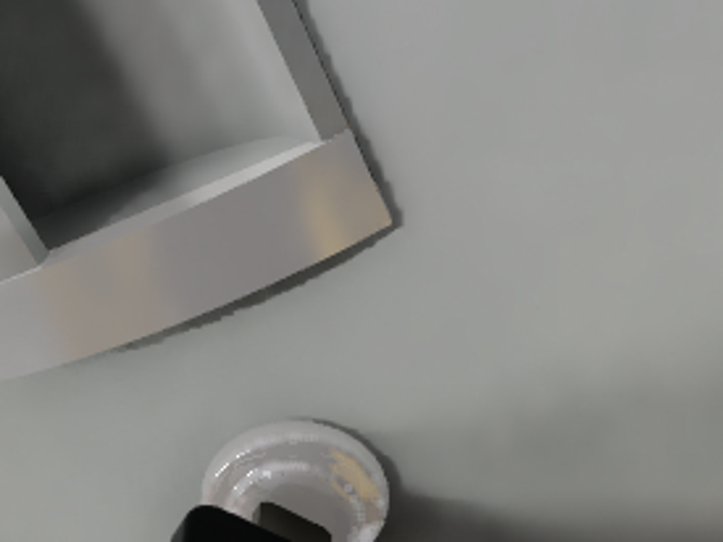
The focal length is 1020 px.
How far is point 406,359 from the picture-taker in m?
0.10

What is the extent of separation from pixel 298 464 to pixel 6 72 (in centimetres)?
4.6

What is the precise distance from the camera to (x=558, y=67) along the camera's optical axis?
0.08m

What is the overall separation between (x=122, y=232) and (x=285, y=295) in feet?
0.05

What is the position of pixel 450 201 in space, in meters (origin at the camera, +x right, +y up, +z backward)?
(0.008, 0.006, -0.089)

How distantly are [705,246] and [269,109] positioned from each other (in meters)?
0.04

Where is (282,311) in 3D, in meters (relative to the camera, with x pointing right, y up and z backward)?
(-0.007, -0.004, -0.094)

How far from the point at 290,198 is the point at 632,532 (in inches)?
2.04

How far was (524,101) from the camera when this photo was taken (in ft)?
0.28

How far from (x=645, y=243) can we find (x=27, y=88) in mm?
59

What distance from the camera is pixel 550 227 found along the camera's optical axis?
91 millimetres

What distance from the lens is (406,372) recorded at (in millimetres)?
97

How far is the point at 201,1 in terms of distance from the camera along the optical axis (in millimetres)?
88

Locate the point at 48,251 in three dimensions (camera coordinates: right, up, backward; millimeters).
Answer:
(-28, 2, -91)

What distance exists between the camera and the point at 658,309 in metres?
0.10

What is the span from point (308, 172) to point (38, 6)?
0.100 feet

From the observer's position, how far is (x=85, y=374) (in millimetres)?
96

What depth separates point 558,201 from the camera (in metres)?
0.09
